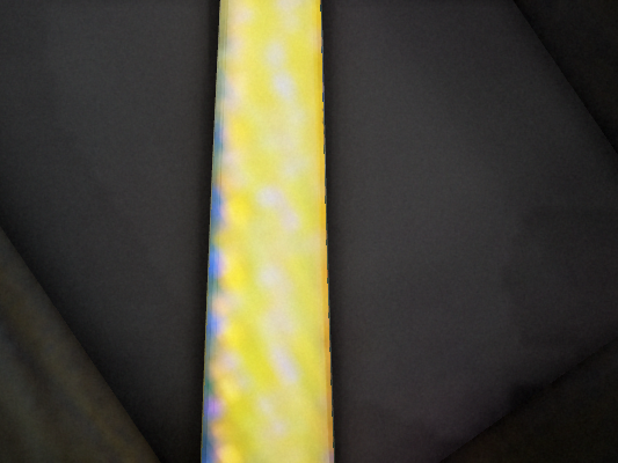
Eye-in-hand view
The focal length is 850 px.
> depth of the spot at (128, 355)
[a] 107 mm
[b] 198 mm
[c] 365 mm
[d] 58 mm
b
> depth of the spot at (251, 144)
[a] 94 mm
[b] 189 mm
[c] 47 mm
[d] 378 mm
b
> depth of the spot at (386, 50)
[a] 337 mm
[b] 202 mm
b
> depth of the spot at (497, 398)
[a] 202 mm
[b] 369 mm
a
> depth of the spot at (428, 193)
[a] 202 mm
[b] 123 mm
a
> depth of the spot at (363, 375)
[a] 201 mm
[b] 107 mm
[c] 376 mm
a
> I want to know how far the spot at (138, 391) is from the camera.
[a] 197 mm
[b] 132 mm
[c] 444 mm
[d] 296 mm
a
